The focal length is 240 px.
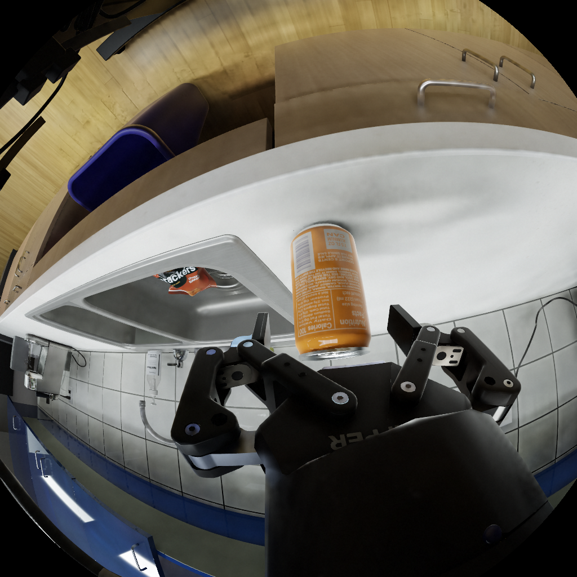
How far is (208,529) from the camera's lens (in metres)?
0.430

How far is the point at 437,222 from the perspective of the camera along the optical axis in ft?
0.611

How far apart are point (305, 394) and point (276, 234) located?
15.2cm

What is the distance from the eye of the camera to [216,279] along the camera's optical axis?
628mm

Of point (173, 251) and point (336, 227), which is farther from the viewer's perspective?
point (173, 251)

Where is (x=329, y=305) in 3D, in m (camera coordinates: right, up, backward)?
(0.027, -0.011, -0.158)

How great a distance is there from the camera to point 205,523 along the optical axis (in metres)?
0.461

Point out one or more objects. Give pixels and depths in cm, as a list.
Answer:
- low door (32, 257): 54.8 cm
- espresso machine (49, 363): 77.8 cm
- orange soda can (321, 248): 17.5 cm

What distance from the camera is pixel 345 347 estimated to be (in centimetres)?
14.9

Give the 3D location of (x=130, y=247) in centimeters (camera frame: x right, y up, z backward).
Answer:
(-15.7, 4.1, -19.9)

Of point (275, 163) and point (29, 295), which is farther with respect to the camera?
point (29, 295)

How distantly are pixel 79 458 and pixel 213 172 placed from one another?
148.2cm

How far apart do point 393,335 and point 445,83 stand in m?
0.257

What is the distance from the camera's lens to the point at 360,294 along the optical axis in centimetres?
16.8

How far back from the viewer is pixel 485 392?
6.6cm

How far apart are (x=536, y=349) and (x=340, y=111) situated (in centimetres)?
89.6

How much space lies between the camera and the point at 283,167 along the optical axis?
0.145 meters

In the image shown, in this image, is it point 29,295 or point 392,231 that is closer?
point 392,231
